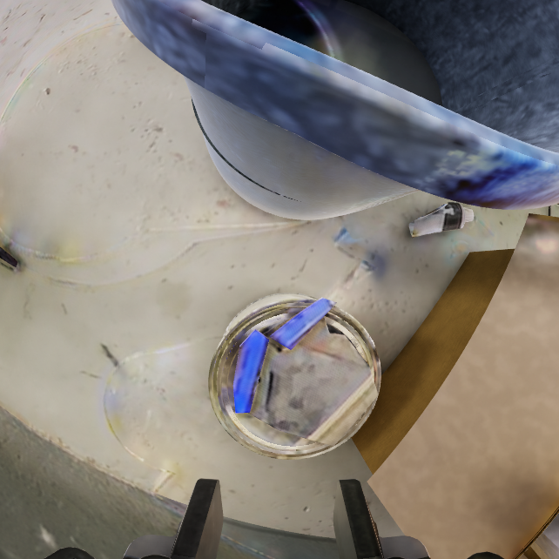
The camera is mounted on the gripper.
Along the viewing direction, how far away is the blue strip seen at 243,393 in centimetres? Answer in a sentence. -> From the lens, the blue strip seen at 243,393 is about 25.1 cm away.
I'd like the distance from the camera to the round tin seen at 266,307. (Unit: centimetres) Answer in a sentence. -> The distance from the camera to the round tin seen at 266,307 is 26.4 cm.
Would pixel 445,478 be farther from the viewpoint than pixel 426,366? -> No
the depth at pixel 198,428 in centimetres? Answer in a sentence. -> From the look of it, pixel 198,428 is 34.7 cm from the camera.
